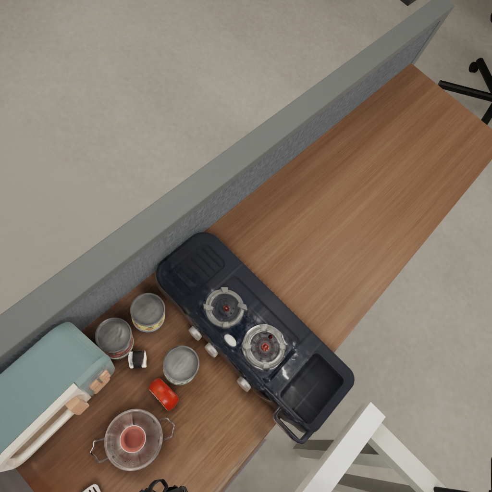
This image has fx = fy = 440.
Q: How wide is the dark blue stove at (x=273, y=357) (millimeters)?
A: About 164 mm across.
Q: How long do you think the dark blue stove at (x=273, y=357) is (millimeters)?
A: Roughly 440 mm at its longest.
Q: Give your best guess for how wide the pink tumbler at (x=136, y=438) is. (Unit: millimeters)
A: Probably around 43 mm.
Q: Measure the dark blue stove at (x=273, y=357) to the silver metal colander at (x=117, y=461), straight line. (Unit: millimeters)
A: ~326 mm
